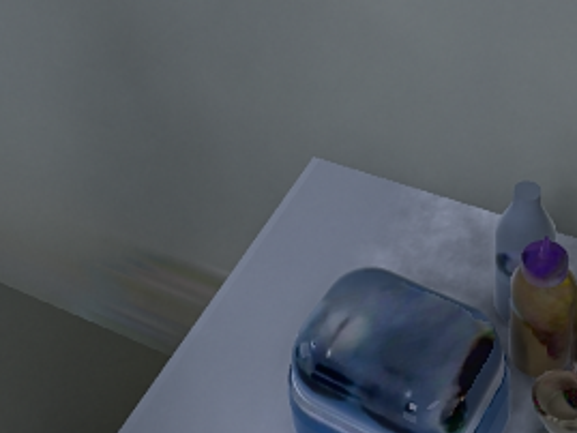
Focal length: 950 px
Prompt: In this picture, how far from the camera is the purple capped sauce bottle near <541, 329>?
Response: 95.4 centimetres

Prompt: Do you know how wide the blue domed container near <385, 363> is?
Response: 19.1 centimetres

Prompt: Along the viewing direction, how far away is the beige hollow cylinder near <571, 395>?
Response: 96.1 centimetres

